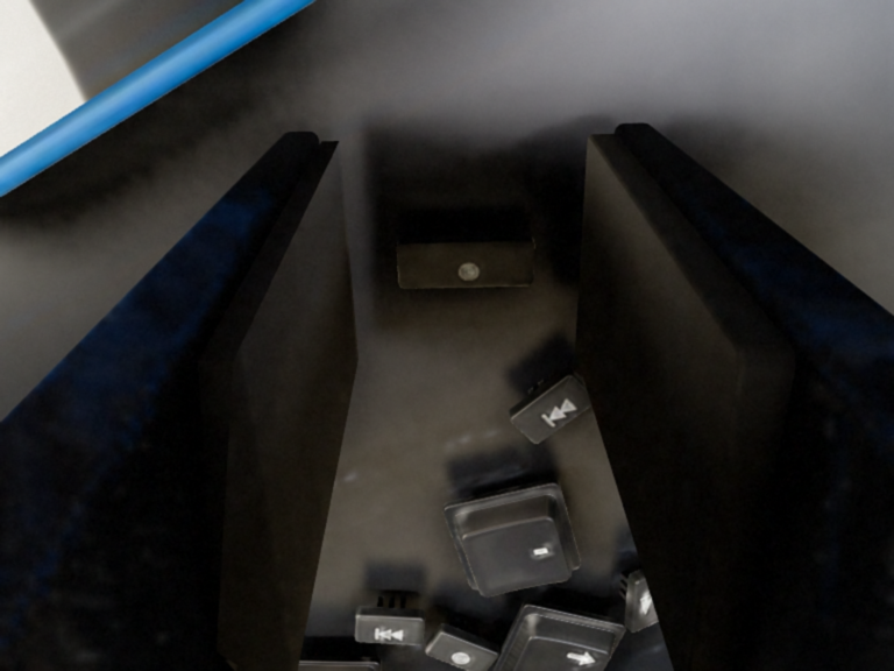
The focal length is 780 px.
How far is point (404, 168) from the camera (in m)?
0.100
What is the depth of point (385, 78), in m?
0.095
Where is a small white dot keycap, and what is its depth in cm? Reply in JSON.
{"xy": [477, 654], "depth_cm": 13.1}
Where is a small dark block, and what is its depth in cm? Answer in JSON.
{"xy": [512, 252], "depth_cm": 9.8}
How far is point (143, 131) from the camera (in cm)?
9.8
